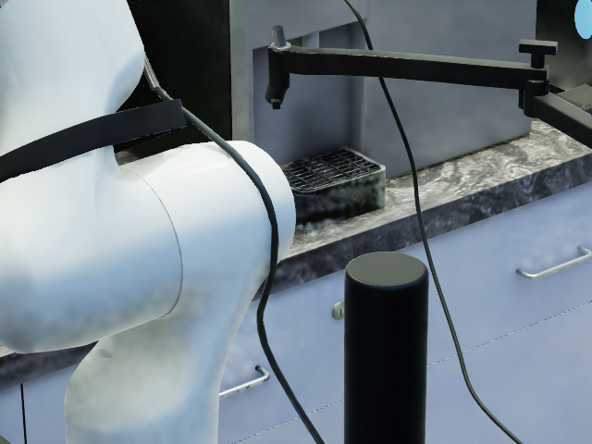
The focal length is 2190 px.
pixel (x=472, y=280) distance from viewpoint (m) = 2.56
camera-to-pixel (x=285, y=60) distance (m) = 1.95
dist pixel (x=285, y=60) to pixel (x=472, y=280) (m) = 0.68
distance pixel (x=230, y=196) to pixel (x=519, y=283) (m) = 1.14
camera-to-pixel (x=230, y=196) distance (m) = 1.52
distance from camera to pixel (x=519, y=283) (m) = 2.61
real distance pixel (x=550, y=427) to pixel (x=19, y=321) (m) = 1.41
